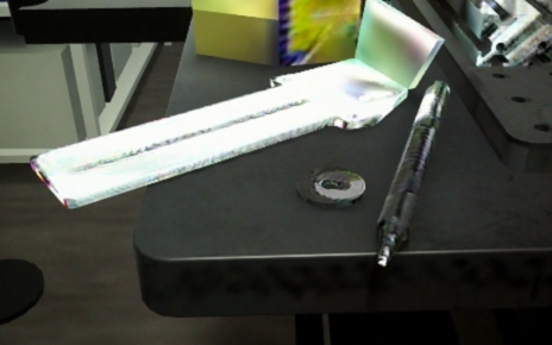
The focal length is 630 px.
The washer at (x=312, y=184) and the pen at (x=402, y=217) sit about 42 millimeters from each other.
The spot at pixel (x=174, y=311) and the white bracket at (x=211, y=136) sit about 78 millimeters from each other.
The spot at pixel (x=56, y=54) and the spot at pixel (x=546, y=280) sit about 1614 millimeters from each other.
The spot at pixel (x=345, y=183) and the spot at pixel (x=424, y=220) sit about 32 millimeters from each other.
